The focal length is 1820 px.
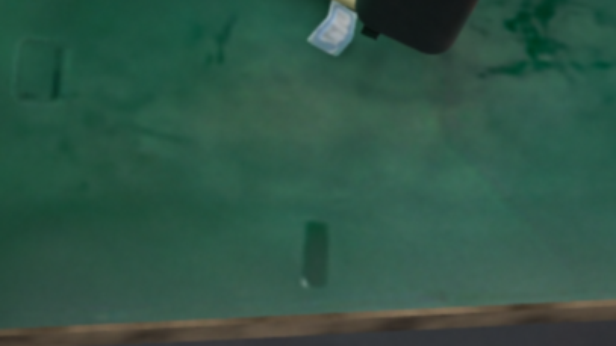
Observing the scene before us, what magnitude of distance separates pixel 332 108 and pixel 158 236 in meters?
0.100

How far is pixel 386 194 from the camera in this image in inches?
31.15

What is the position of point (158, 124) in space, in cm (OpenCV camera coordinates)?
(-6.5, -2.1, 78.7)

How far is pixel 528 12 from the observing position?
839mm

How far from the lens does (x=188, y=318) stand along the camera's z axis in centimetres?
75.4

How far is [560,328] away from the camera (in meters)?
1.629

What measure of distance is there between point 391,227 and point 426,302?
3.7 cm

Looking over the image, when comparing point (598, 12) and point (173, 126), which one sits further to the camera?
point (598, 12)

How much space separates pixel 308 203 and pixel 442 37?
121 mm

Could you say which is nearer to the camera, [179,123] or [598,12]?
[179,123]

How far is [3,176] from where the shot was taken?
0.766 metres

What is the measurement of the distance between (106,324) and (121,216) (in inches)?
1.88

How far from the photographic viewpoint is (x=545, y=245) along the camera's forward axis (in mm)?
794

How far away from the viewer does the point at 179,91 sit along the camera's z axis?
0.795 m

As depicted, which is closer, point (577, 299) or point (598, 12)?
point (577, 299)

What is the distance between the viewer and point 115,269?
75.8 centimetres

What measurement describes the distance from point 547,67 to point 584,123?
0.103 feet

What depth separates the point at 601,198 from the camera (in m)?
0.807

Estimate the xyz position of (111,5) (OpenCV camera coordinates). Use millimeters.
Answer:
(-87, -75, 807)

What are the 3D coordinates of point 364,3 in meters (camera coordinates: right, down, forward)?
(0.022, -0.065, 0.700)
